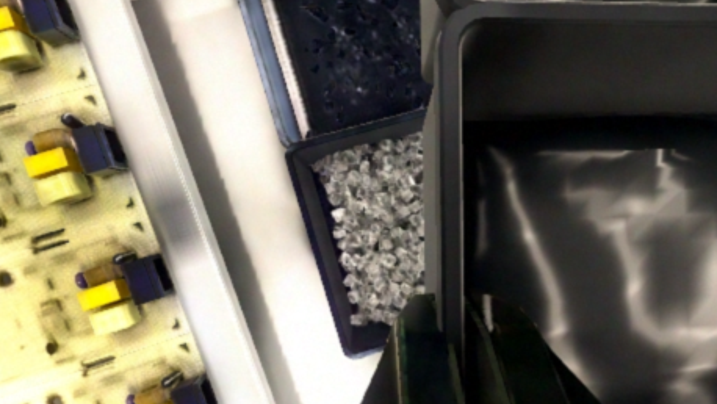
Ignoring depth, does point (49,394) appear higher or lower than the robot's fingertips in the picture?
lower
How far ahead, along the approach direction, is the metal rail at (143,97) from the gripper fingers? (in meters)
0.161
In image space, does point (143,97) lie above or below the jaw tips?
above
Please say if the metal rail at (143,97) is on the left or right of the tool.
left
